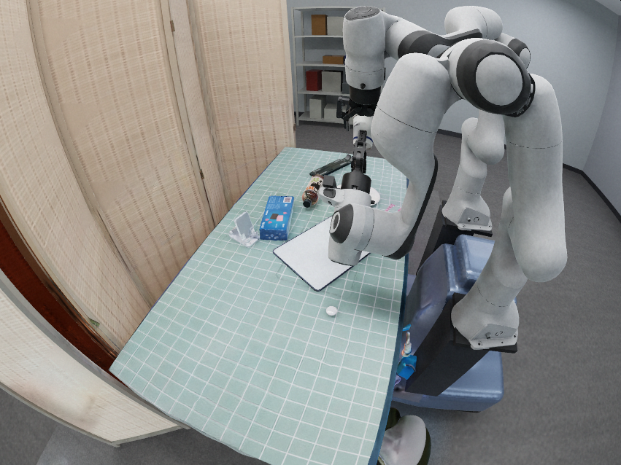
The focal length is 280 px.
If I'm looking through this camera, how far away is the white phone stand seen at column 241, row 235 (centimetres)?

89.3

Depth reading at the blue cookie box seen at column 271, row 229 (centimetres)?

90.6

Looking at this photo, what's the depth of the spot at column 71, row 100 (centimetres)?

57.1

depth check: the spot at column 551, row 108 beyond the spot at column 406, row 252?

No

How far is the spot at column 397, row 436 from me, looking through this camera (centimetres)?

86.1

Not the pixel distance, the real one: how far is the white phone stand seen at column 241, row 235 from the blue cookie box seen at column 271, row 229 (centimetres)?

10.0

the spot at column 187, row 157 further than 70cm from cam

Yes

